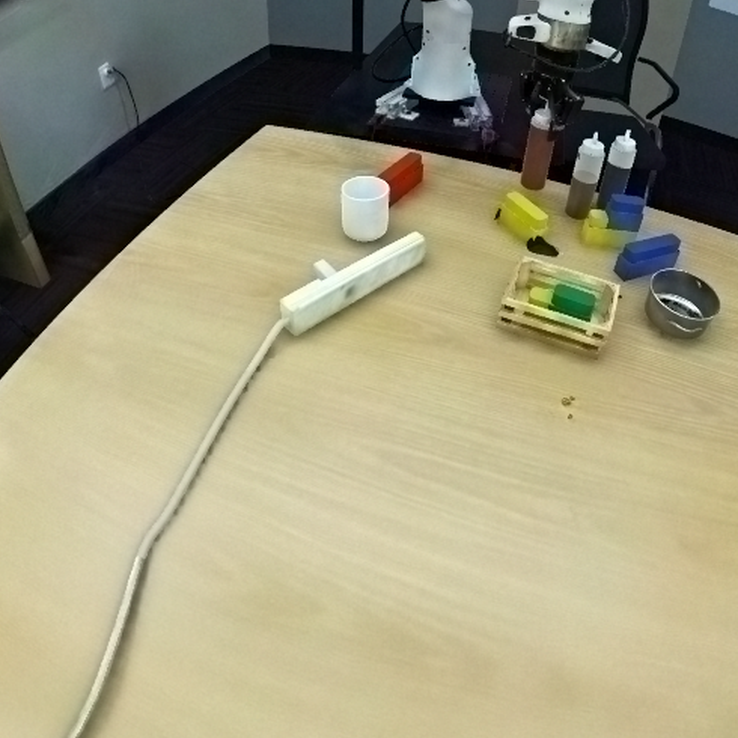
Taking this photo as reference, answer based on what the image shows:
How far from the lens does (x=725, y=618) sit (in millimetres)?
538

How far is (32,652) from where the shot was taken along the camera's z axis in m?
0.526

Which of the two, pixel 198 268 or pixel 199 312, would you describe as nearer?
pixel 199 312

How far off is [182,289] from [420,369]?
1.326 ft

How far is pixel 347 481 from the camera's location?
680 millimetres

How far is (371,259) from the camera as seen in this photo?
0.871 metres

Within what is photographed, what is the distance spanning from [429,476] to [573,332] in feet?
0.969

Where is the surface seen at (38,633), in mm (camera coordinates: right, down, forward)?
(-370, 289, 542)

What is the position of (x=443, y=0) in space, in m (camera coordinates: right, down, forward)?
(0.143, -0.790, 1.095)

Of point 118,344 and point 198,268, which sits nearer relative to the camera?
point 118,344

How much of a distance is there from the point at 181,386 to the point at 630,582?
2.006 feet

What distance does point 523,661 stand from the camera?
1.741 feet

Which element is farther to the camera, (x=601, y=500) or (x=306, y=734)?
(x=601, y=500)

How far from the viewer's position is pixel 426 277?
92.1 cm

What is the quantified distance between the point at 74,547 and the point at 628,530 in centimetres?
64.5

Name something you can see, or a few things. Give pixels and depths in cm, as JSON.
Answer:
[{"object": "wooden basket", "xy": [515, 289], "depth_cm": 89.6}]

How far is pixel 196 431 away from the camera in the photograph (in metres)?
0.727

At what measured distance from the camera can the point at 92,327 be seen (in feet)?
2.802
